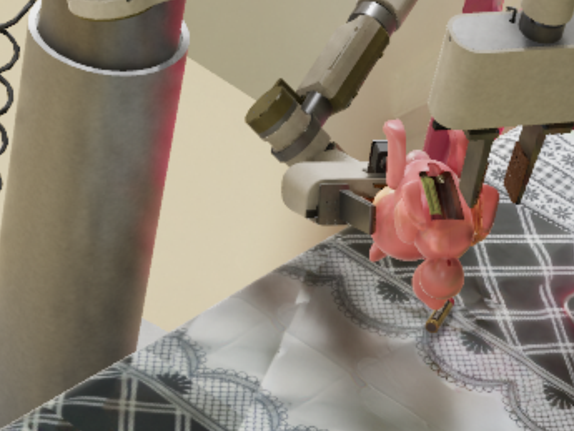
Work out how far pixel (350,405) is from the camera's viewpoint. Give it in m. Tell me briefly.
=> Around 2.69 m.
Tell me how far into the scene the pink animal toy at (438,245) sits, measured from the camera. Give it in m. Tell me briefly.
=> 2.49 m, roughly.
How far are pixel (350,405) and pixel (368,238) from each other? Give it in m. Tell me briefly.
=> ~0.26 m
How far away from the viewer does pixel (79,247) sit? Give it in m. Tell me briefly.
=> 2.87 m, roughly.
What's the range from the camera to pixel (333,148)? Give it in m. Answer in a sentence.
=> I'd say 2.88 m.
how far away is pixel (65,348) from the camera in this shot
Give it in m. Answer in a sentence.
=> It's about 2.94 m away.
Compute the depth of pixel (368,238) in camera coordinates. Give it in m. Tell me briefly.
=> About 2.90 m.
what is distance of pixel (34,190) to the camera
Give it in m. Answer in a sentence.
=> It's about 2.85 m away.
